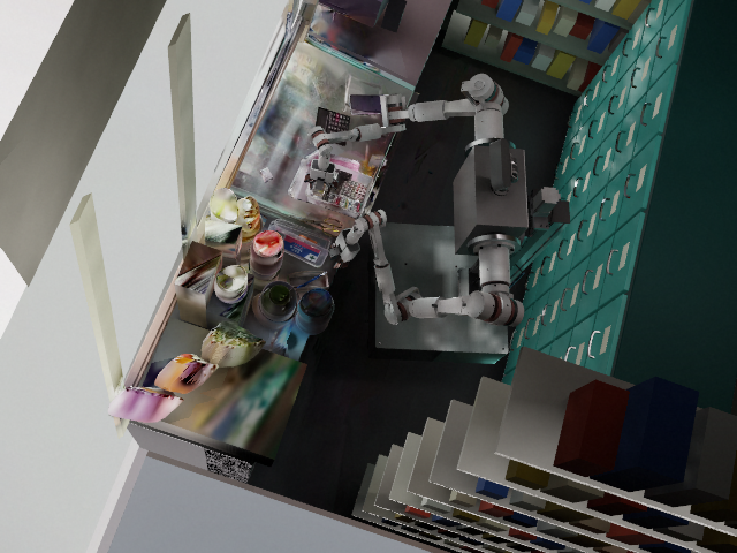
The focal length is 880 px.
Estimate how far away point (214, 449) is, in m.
3.026
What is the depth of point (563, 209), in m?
2.937
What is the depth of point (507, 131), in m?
4.460
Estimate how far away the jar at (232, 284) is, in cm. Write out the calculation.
True size: about 10.6 cm
Opposite edges: (214, 284), (247, 284)
Apparent size = 247 - 214 = 33 px
Depth = focal length * true size / apparent size = 880 * 10.6 / 33 = 282.7 cm
